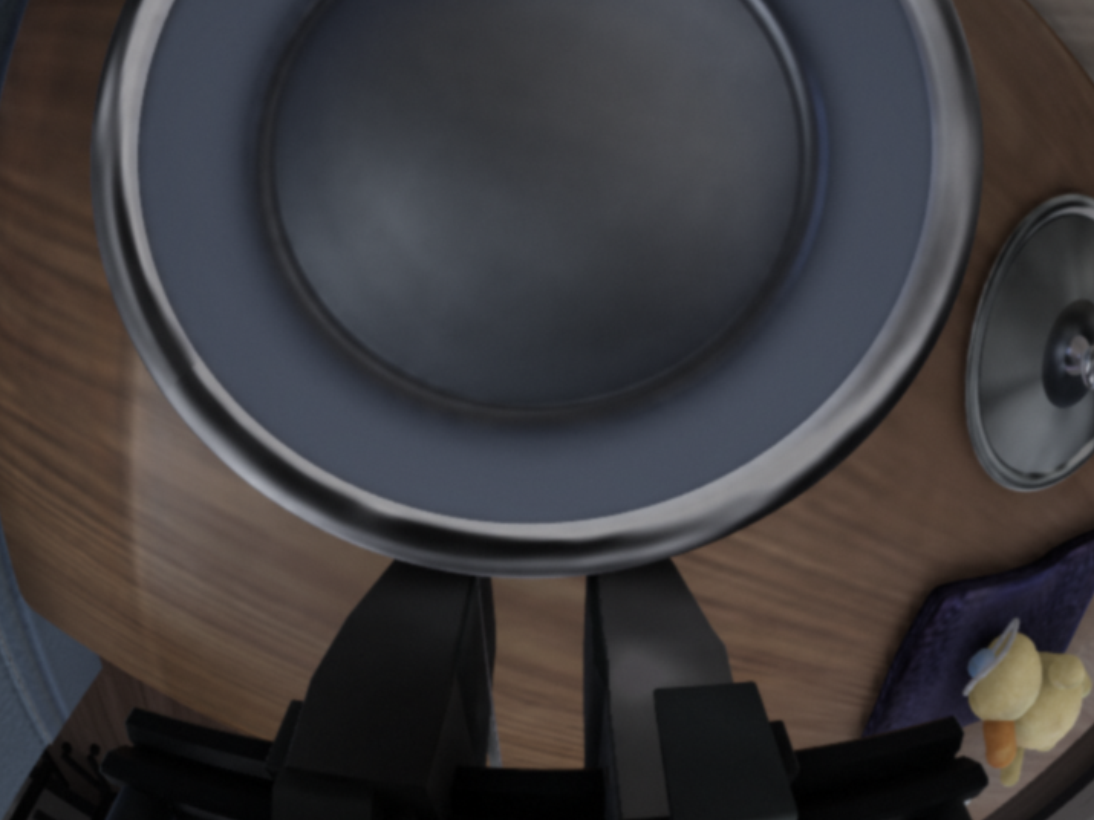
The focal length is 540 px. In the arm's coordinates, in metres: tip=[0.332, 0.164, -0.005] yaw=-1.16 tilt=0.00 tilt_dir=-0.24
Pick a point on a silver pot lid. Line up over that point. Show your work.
Silver pot lid: at (1047, 384)
Where the gripper would land: (546, 455)
Error right in the image ≈ 0.138 m
Error up in the image ≈ 0.025 m
Image right, in the arm's axes = (cos(yaw), sin(yaw)) = (cos(-1.16), sin(-1.16)) = (0.399, -0.917)
Image up, in the arm's axes = (-sin(yaw), cos(yaw)) = (0.917, 0.399)
Move = error right × image right + error up × image up = 0.138 × (0.399, -0.917) + 0.025 × (0.917, 0.399) = (0.078, -0.117) m
New position = tip + move = (0.332, 0.164) + (0.078, -0.117) = (0.410, 0.047) m
Distance to move = √(0.078² + (-0.117)²) = 0.141 m
Already lined up (within 0.02 m)? 0.141 ≥ 0.02, so no
